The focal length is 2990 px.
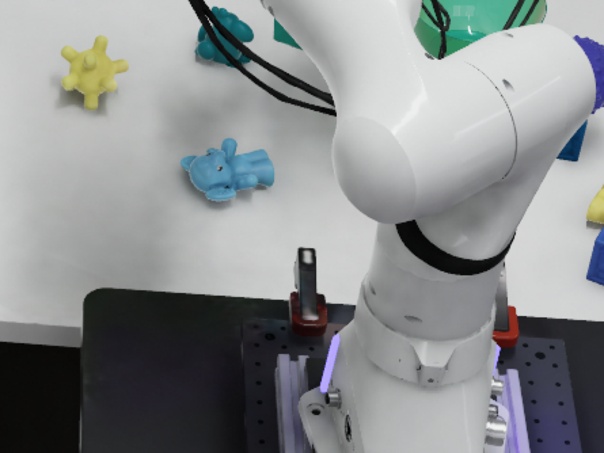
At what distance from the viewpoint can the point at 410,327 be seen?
2.516 metres

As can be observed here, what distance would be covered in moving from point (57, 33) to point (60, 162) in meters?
0.223

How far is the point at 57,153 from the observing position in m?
3.121

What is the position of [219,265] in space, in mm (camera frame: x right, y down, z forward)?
(-84, 39, 3019)

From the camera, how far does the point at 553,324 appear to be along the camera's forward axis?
2.850m

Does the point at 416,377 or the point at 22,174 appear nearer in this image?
the point at 416,377

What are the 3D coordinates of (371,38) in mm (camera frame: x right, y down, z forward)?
(56, -151, 2406)

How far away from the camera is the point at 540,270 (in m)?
3.078

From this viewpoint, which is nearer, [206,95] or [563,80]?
[563,80]

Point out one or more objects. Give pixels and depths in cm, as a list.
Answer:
- yellow spiky toy [90, 65]: 314.5 cm
- blue toy [224, 174]: 308.5 cm

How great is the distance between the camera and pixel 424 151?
2345mm

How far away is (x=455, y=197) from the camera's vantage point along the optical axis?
2.382 meters

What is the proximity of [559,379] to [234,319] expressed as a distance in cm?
30.8

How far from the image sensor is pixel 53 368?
3.764 meters

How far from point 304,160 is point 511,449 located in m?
0.598

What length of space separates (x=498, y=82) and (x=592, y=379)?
487 millimetres

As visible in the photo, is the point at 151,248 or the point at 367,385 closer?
the point at 367,385

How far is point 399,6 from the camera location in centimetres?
242.1
